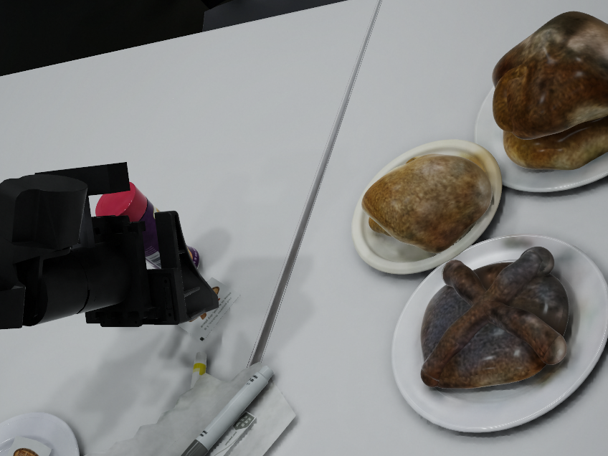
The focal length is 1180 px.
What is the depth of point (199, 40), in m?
1.49
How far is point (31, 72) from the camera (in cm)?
169.1
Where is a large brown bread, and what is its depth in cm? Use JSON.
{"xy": [568, 56], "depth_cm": 97.6}
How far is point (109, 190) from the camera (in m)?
1.01
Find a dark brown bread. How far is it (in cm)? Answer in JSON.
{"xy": [479, 337], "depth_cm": 93.3}
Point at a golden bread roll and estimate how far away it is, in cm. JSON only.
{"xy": [445, 188], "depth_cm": 101.2}
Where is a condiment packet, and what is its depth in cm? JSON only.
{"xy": [31, 454], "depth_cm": 117.9}
